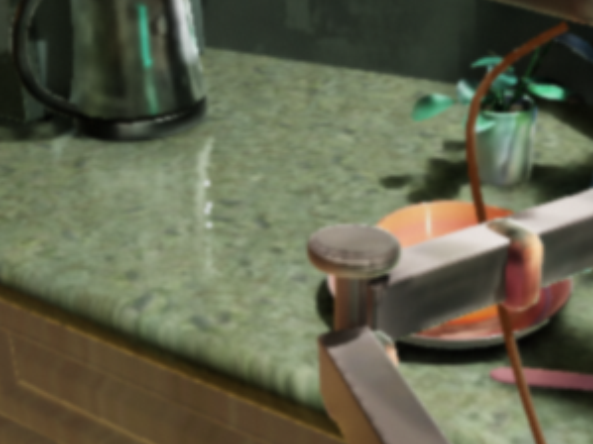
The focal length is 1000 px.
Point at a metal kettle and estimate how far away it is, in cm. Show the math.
Location: (157, 68)
Edges: (10, 43), (192, 24)
Size in the image = √((192 − 10)² + (43 − 24)²) = 183 px
Real size ≈ 21.2 cm
Distance from the camera = focal length × real size ÷ size in the image = 1000 × 21.2 ÷ 183 = 115.8 cm
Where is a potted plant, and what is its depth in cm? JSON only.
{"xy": [512, 147], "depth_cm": 96.2}
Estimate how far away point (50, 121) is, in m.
1.259
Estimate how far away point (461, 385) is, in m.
0.680
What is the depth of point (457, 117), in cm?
117.7
